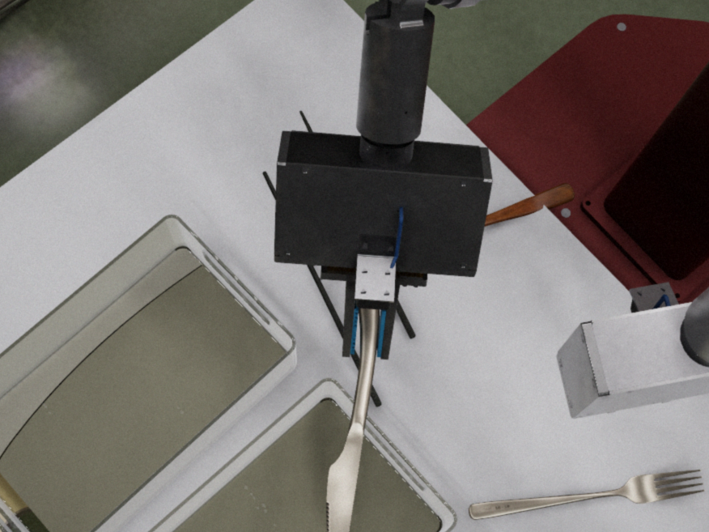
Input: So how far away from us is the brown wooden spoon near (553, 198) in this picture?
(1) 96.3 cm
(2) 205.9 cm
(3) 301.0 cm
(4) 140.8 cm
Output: 1
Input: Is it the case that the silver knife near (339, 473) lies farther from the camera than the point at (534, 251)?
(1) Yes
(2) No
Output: 2
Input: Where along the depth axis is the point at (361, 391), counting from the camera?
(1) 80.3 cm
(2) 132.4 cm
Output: 1
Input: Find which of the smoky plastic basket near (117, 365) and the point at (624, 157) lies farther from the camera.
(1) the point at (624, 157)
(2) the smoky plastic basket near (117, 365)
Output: 1
